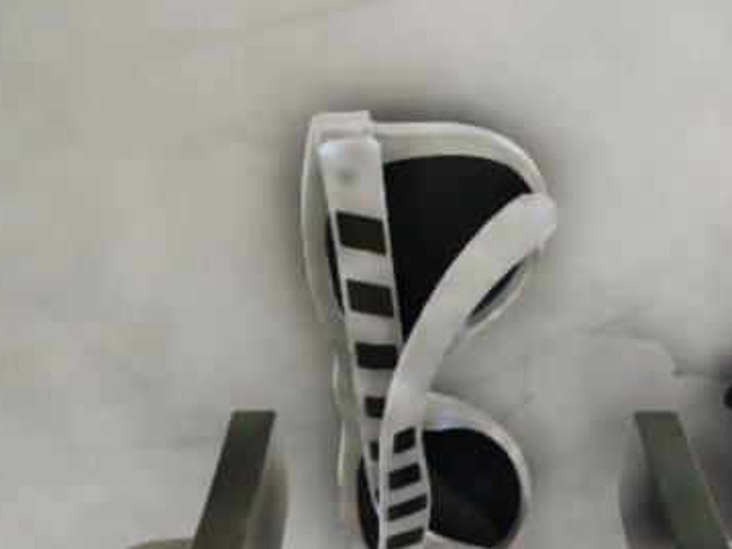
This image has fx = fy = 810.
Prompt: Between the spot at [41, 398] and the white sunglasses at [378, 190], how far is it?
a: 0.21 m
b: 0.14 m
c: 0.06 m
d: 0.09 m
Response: d: 0.09 m

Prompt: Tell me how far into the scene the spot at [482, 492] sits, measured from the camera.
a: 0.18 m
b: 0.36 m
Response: a: 0.18 m

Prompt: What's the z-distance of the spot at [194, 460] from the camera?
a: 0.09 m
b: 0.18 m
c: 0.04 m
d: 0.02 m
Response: b: 0.18 m

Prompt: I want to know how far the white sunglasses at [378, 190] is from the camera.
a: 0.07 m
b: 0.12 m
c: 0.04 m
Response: b: 0.12 m

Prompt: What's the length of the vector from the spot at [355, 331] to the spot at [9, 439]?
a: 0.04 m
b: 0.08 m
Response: b: 0.08 m

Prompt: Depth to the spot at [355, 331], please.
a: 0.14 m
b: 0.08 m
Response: a: 0.14 m

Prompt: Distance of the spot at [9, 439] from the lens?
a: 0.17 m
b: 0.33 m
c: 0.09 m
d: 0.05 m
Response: a: 0.17 m

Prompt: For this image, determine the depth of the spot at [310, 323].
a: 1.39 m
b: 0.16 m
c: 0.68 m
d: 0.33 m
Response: b: 0.16 m

